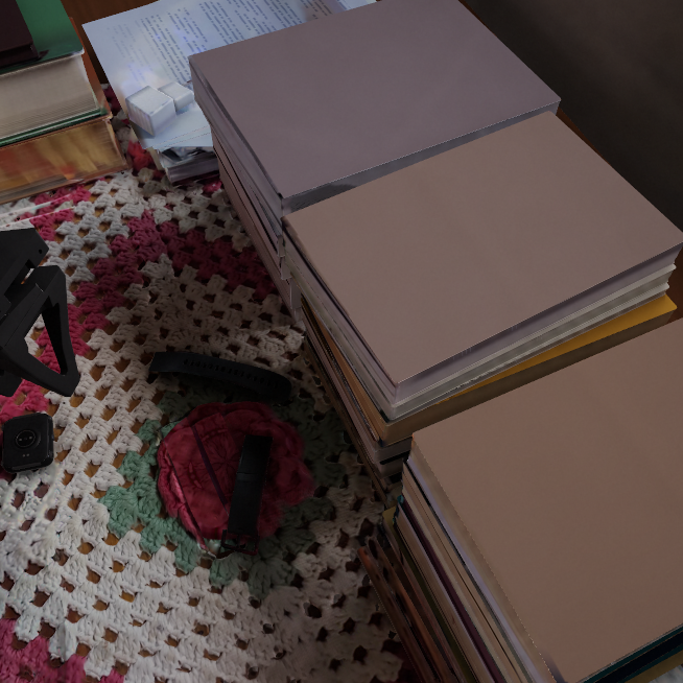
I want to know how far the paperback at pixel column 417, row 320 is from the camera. ~17.3 inches
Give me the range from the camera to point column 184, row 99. ~28.1 inches
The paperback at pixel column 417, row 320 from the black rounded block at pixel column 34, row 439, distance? ~12.3 inches
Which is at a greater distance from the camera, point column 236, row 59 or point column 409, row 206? point column 236, row 59
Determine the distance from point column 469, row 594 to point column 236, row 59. ~16.7 inches
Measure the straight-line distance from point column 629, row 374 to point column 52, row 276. ~12.8 inches
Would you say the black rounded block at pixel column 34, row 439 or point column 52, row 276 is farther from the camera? the black rounded block at pixel column 34, row 439
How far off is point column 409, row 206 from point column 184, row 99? ~12.8 inches
